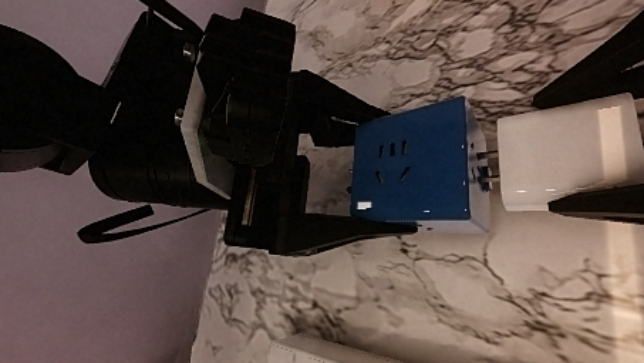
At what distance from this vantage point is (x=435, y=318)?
158mm

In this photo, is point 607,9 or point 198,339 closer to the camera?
point 607,9

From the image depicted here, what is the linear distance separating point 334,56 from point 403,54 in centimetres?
8.3

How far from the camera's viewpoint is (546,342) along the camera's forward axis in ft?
0.412

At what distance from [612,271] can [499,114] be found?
0.317 feet

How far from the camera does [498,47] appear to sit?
0.178m

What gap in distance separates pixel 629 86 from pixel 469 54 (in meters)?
0.100

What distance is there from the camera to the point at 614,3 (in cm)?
14.6

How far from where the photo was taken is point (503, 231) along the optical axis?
14.8 cm

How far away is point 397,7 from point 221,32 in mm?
232

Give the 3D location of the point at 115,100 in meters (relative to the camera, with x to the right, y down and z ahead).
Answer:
(-0.112, -0.044, 0.143)

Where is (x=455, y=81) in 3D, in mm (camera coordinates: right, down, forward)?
(95, -70, 190)

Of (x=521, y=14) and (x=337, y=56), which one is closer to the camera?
(x=521, y=14)

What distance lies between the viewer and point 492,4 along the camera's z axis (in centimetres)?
18.9

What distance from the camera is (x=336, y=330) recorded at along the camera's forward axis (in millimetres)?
197

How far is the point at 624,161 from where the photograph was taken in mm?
95

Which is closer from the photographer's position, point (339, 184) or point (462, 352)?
point (462, 352)
